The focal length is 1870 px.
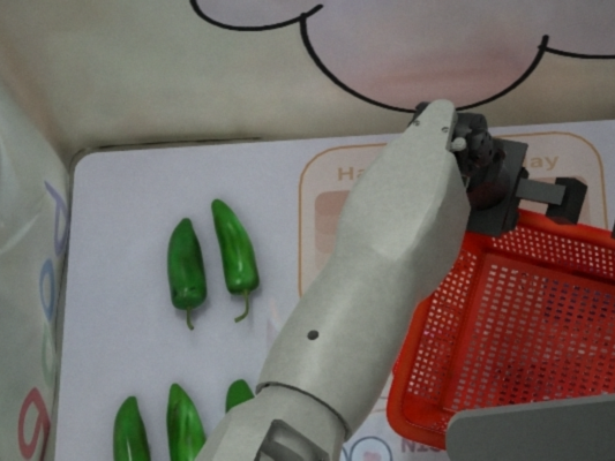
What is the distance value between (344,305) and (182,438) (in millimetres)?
464

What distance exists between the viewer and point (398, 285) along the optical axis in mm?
1669

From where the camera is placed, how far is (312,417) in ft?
5.253

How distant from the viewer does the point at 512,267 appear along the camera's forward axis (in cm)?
205.4

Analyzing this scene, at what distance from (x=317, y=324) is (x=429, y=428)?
36.5cm

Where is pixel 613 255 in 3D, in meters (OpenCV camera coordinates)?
(0.319, 0.026, 1.954)

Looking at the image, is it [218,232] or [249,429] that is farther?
[218,232]

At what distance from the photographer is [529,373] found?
2031mm

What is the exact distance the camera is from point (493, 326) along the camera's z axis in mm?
2049

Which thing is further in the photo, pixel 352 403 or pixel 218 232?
pixel 218 232

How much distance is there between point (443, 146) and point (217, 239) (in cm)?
51.1

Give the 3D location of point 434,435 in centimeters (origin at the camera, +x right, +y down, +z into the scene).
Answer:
(13.2, 21.3, 195.1)

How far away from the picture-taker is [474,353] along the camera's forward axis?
2.049m

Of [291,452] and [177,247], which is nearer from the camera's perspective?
[291,452]

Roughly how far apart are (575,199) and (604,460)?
82.2 centimetres

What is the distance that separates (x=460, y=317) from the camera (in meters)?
2.052

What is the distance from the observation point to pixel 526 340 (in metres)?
2.037

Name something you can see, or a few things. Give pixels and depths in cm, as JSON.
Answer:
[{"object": "green pepper", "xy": [184, 242], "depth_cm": 216.1}, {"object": "red plastic basket", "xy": [418, 409], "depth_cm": 199.9}]
